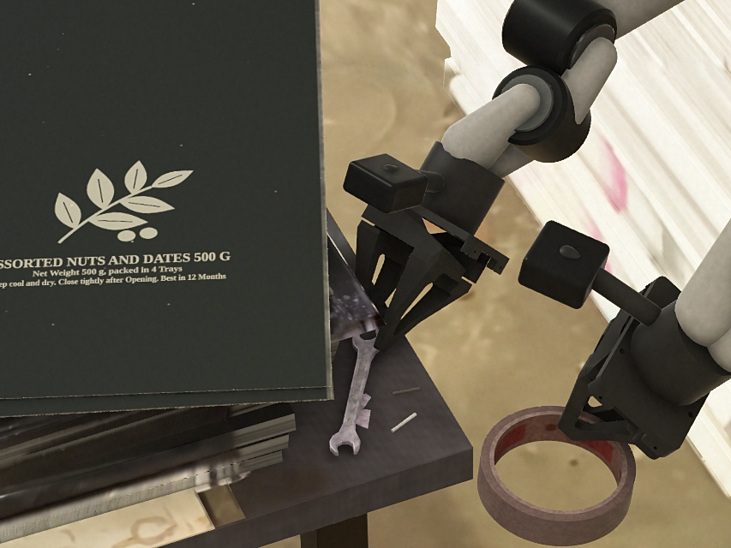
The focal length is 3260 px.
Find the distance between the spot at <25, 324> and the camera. 217 cm
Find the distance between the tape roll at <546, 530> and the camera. 196 cm
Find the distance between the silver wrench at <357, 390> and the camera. 225 cm
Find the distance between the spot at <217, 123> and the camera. 231 cm
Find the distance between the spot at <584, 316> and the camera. 344 cm
